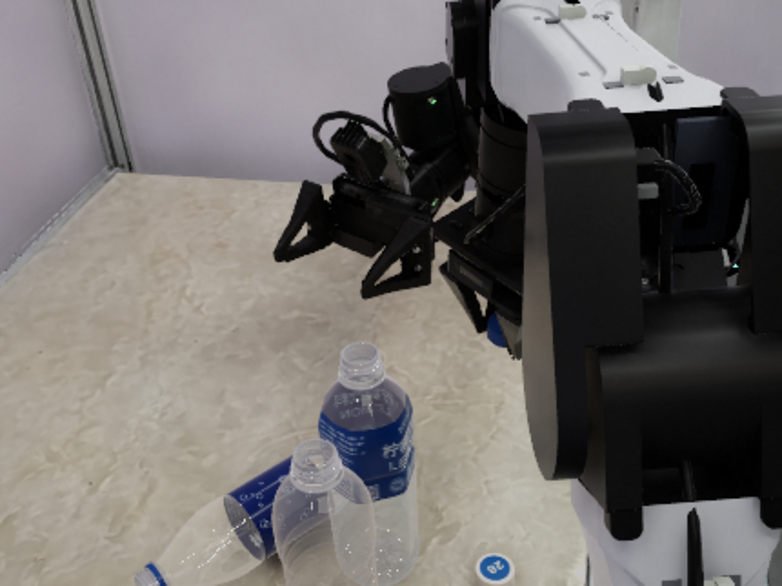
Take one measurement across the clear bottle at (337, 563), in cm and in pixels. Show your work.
True size ≈ 5.8 cm
Opposite edges: (283, 572), (376, 558)
Size in pixels = sqrt((376 - 283)^2 + (572 - 558)^2) = 94 px
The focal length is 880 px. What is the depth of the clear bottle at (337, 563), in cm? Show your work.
Distance from the camera = focal length * true size / size in pixels = 880 * 5.8 / 94 = 54.3 cm
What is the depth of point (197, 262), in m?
1.07
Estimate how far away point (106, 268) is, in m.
1.08
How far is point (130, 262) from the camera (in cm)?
108.3
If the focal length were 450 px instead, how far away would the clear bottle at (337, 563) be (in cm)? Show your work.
Distance from the camera = focal length * true size / size in pixels = 450 * 5.8 / 94 = 27.8 cm
